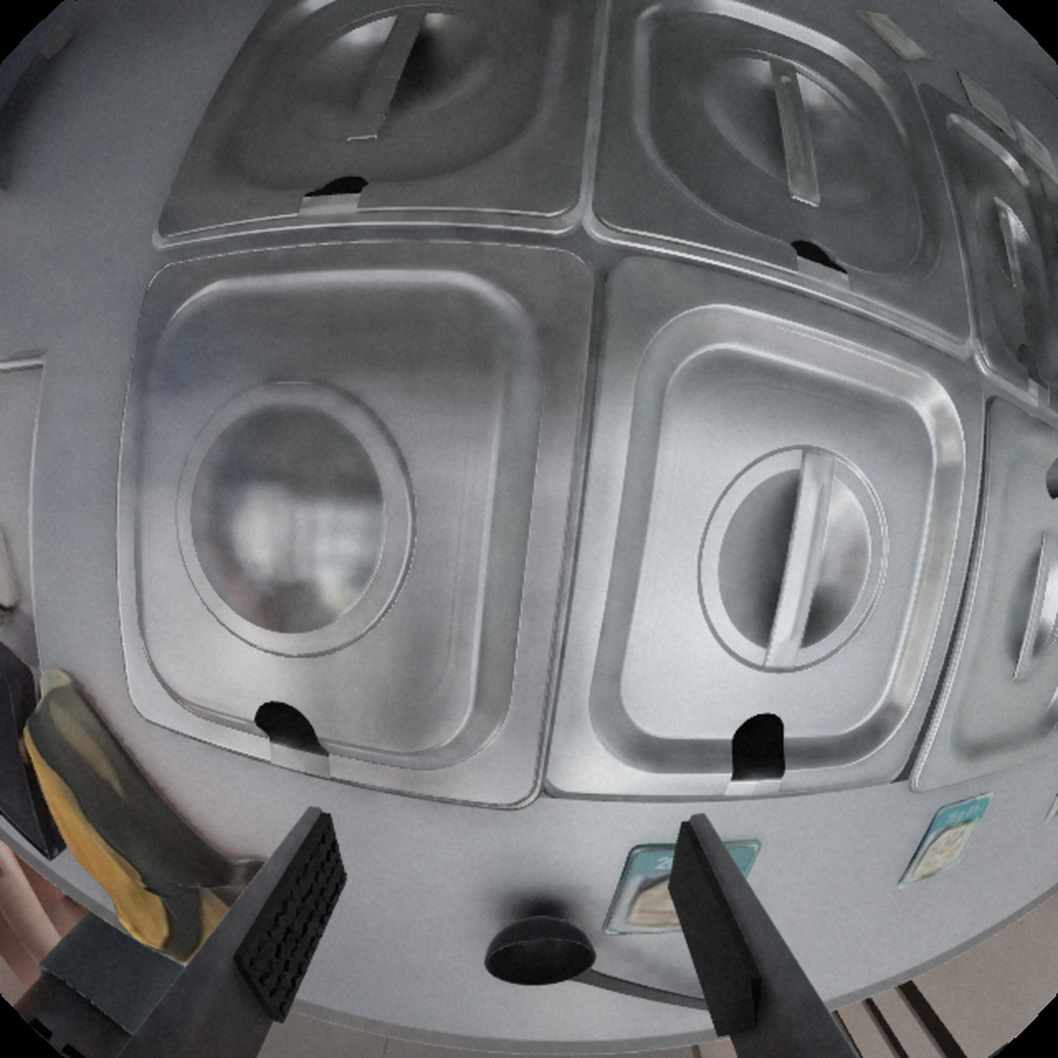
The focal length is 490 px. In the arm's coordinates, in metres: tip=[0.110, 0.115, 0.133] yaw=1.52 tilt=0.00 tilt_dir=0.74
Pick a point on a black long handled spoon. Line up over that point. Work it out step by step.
Black long handled spoon: pixel (559, 956)
Going straight down, the gripper lands at: (509, 779)
Gap right in the picture ≈ 0.018 m
Gap up in the picture ≈ -0.092 m
Picture right, in the arm's axes = (cos(yaw), sin(yaw)) = (cos(1.52), sin(1.52)) = (0.051, 0.999)
Picture up, in the arm's axes = (-sin(yaw), cos(yaw)) = (-0.999, 0.051)
Move = gap right × picture right + gap up × picture up = 0.018 × (0.051, 0.999) + (-0.092) × (-0.999, 0.051) = (0.093, 0.013) m
Goal = tip + move = (0.110, 0.115) + (0.093, 0.013) = (0.203, 0.128) m
Length of the move = √(0.093² + 0.013²) = 0.094 m
Lined up already (within 0.02 m)? 0.094 ≥ 0.02, so no
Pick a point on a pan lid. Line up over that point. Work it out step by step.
Pan lid: pixel (834, 531)
Going straight down, the gripper lands at: (509, 779)
Gap right in the picture ≈ 0.114 m
Gap up in the picture ≈ 0.075 m
Picture right, in the arm's axes = (cos(yaw), sin(yaw)) = (cos(1.52), sin(1.52)) = (0.051, 0.999)
Picture up, in the arm's axes = (-sin(yaw), cos(yaw)) = (-0.999, 0.051)
Move = gap right × picture right + gap up × picture up = 0.114 × (0.051, 0.999) + 0.075 × (-0.999, 0.051) = (-0.069, 0.118) m
Goal = tip + move = (0.110, 0.115) + (-0.069, 0.118) = (0.041, 0.233) m
Length of the move = √((-0.069)² + 0.118²) = 0.137 m
Lined up already (within 0.02 m)? 0.137 ≥ 0.02, so no
